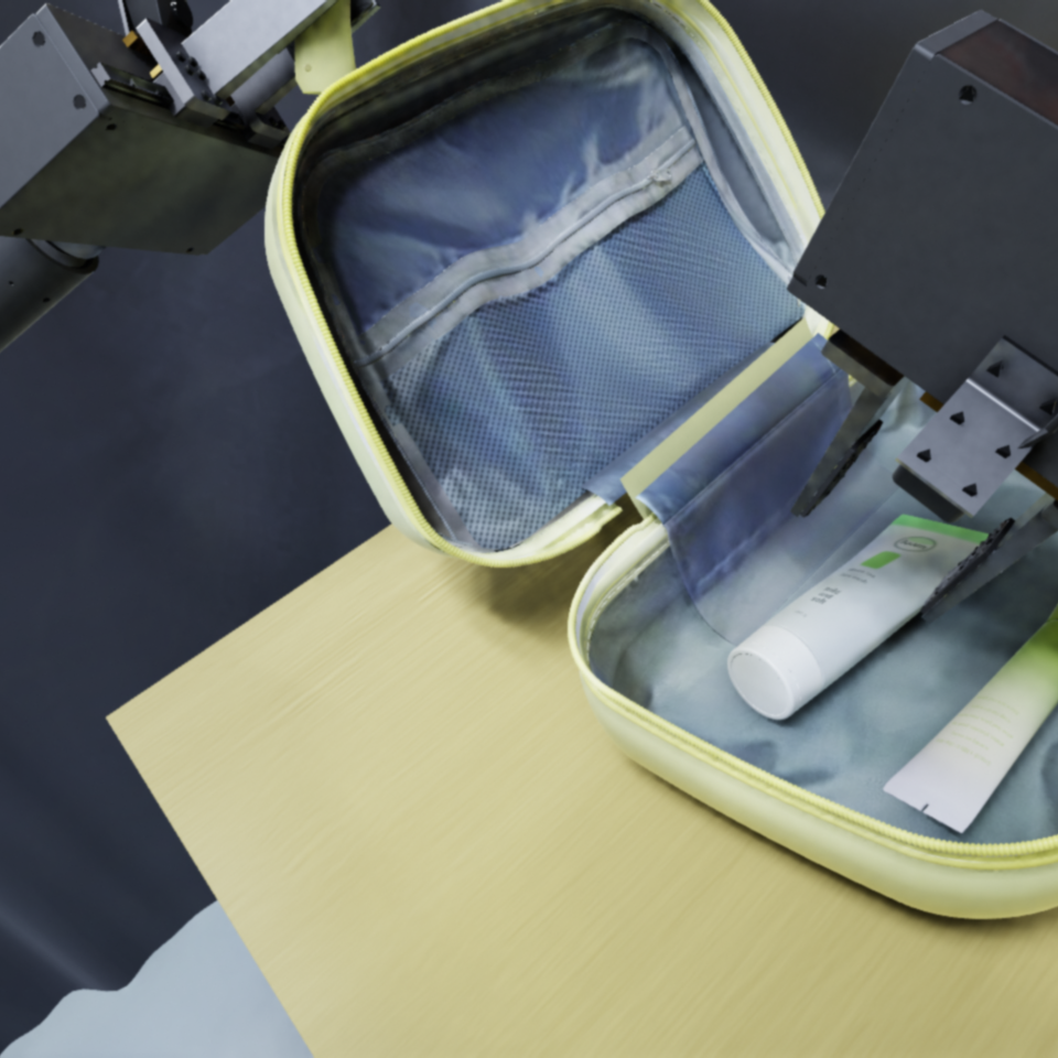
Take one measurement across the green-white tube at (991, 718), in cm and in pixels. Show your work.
Real span ≈ 2.9 cm
Edge pixels: (972, 699), (1023, 750)
Span in the image = √((1023 − 972)² + (750 − 699)²) = 72 px
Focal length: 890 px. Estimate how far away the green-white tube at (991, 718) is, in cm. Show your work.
Depth = focal length × real span / span in the image = 890 × 2.9 / 72 = 35.8 cm
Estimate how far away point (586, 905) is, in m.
0.364
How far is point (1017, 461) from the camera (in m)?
0.259
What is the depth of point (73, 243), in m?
0.409
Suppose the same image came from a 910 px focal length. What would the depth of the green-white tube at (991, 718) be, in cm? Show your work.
Depth = focal length × real span / span in the image = 910 × 2.9 / 72 = 36.7 cm
